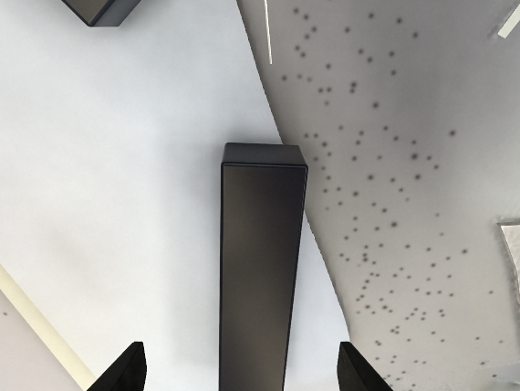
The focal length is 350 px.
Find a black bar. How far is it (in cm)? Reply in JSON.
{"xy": [256, 253], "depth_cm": 14.9}
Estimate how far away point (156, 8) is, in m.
0.14
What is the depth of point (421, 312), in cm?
20.1
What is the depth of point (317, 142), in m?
0.16
